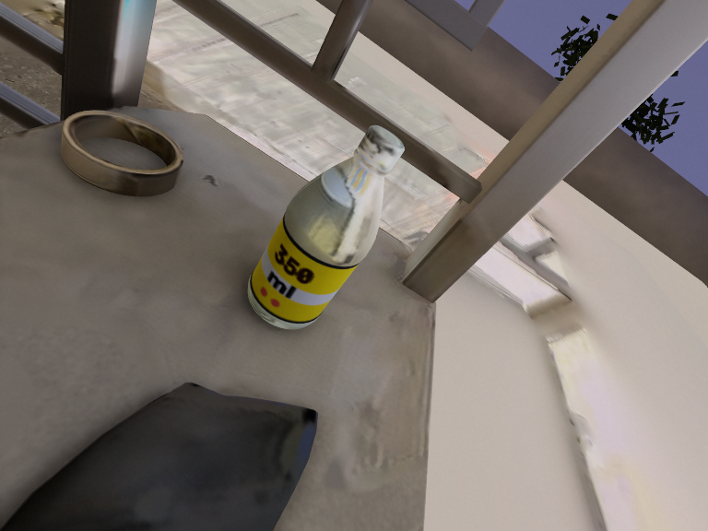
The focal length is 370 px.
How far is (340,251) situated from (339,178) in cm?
4.9

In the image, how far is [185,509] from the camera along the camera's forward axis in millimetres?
180

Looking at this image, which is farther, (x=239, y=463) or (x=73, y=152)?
(x=73, y=152)

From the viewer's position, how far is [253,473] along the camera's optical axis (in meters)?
0.207

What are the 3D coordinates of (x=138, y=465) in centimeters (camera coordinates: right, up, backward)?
(-10.8, -10.0, -18.3)

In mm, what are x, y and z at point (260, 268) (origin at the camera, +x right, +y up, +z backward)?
(-76, -3, -295)

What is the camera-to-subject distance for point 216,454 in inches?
7.98

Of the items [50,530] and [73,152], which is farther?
[73,152]

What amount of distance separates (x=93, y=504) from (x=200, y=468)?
0.152 ft

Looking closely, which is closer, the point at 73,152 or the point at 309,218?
the point at 309,218

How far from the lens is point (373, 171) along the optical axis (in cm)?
23.6

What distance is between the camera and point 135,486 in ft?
0.579

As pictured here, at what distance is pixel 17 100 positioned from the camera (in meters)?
0.479

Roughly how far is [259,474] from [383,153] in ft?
0.668

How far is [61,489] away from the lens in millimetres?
166

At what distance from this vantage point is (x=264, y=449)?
0.717 feet

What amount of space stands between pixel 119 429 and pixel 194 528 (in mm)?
64
